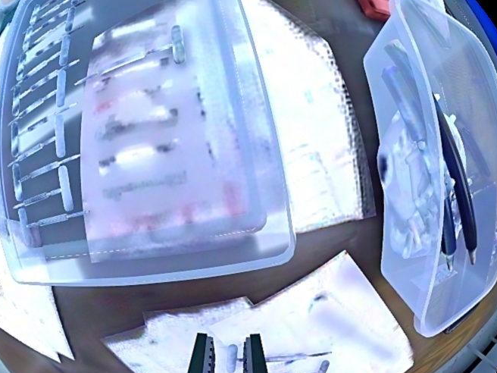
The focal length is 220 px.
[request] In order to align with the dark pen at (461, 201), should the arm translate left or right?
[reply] In the photo, the dark pen at (461, 201) is found to the right of the gripper.
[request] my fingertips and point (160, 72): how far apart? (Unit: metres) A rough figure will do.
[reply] From the end effector fingertips to point (160, 72) it is 0.16 m.
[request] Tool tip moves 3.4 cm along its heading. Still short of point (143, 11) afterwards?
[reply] Yes
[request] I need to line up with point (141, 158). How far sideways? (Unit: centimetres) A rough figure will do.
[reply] The off-center distance of point (141, 158) from the gripper centerline is 5 cm left.
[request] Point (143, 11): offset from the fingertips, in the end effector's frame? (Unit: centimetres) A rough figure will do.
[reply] Measured from the fingertips in gripper coordinates, point (143, 11) lies 6 cm left, 20 cm up and 8 cm forward.
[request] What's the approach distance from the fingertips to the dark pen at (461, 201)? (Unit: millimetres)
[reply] The forward offset of the dark pen at (461, 201) from the gripper's fingertips along the approach axis is 15 mm.
